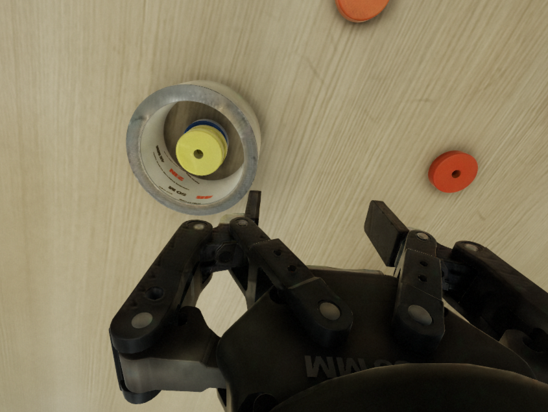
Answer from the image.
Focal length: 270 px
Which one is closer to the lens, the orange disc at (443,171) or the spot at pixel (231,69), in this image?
spot at pixel (231,69)
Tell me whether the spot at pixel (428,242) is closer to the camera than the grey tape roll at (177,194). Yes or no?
yes
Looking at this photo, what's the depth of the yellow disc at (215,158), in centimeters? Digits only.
20.4
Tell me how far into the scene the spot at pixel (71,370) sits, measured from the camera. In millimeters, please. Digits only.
383
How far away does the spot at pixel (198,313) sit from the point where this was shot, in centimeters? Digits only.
8.3
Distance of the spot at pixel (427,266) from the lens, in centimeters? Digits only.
9.8
